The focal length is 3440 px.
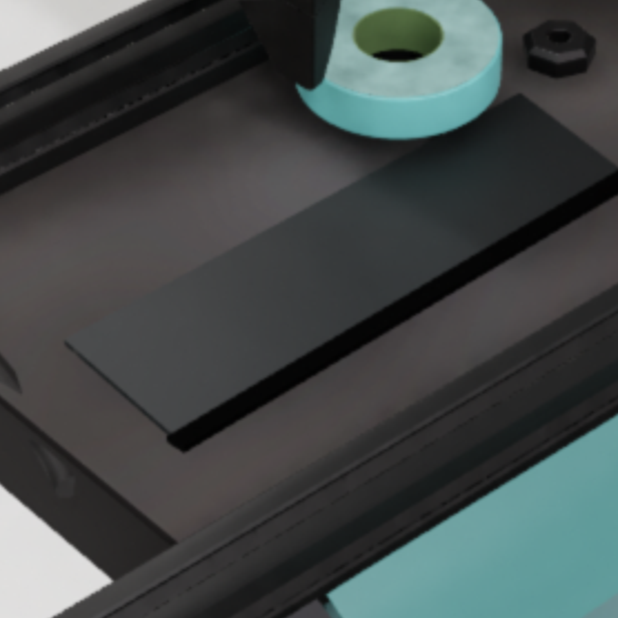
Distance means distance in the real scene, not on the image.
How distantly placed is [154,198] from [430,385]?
9.5cm

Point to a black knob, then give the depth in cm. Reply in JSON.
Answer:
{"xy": [567, 47], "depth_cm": 85.7}

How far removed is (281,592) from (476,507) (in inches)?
1.81

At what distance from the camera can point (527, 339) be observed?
2.463 ft

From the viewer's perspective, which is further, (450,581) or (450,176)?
(450,176)

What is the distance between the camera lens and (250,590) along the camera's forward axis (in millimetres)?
696

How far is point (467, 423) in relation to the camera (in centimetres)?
73.0

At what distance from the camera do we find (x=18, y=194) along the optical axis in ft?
2.71

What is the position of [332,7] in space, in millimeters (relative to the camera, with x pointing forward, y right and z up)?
(788, 5, 69)

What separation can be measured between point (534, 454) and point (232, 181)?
127mm

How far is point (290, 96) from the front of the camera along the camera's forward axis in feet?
2.81

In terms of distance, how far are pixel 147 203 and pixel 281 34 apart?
56 mm

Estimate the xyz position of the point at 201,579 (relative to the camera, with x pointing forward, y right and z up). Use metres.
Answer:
(0.704, -0.022, -0.055)

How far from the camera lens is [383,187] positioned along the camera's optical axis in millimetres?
824

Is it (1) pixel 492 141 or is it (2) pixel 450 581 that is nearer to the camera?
(2) pixel 450 581

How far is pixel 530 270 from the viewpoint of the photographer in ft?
2.63

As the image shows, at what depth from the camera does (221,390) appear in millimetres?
769
